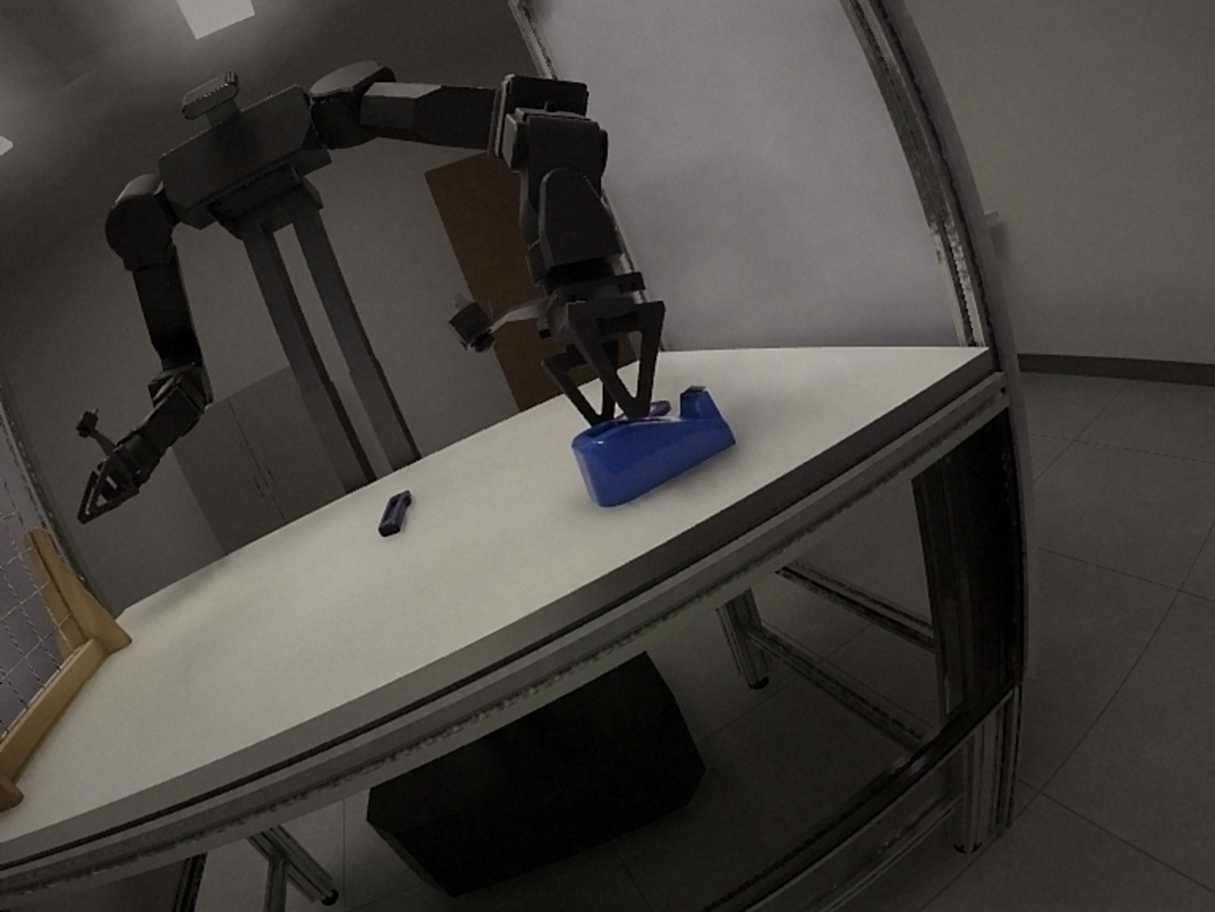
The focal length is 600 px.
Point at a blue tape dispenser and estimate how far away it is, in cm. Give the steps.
Position in the image: (663, 453)
Endpoints: (582, 478), (718, 410)
Size in the image = sqrt((718 - 582)^2 + (478 - 410)^2) = 152 px
Real size: about 11.8 cm
Distance from the camera = focal length * real size / size in the image = 600 * 11.8 / 152 = 46.6 cm
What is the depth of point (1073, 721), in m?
0.759
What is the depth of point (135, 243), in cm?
70.3
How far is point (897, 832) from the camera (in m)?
0.596
